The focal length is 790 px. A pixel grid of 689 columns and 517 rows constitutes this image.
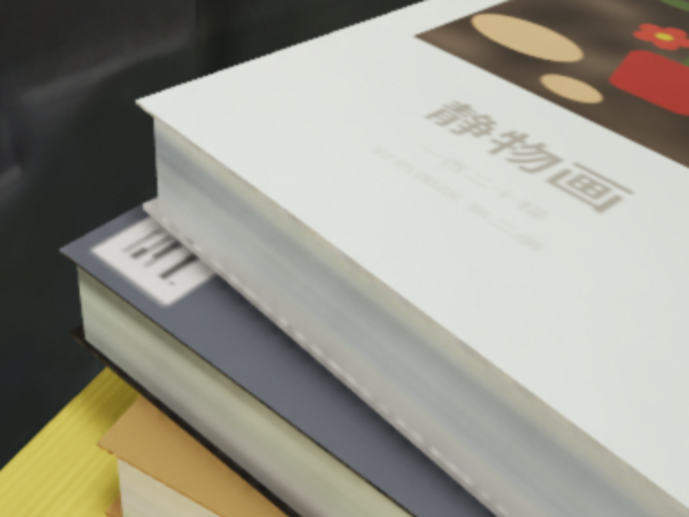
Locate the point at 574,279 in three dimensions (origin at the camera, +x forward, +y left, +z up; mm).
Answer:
(177, -47, -5)

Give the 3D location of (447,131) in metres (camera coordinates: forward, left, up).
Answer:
(0.217, -0.026, 0.033)

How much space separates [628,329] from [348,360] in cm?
6.0

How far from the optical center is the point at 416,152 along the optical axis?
207 millimetres

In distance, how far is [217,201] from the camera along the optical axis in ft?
0.665

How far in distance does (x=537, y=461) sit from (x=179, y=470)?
0.099m

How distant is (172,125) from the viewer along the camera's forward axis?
0.662 ft

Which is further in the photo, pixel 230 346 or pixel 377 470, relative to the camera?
pixel 230 346

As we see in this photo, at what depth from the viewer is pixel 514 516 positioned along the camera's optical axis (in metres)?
0.170

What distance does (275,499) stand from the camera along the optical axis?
0.206 meters

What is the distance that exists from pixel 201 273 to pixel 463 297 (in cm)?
8.2

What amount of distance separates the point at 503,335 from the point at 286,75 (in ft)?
0.354

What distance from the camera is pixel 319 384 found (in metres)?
0.194

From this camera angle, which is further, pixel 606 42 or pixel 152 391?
pixel 606 42

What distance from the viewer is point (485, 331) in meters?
0.160

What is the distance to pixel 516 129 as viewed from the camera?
222mm

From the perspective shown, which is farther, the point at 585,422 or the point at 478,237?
the point at 478,237

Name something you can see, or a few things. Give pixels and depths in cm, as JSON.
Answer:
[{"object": "white book", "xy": [583, 178], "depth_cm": 20.7}]
